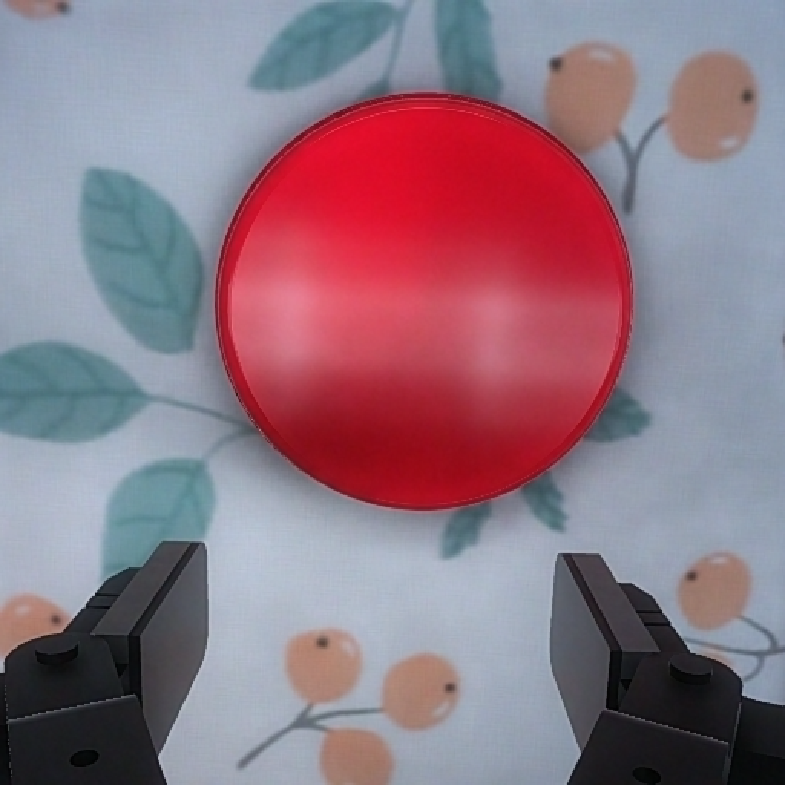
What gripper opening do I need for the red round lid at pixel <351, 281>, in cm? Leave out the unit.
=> 9
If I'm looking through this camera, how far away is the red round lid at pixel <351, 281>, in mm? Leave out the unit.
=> 189
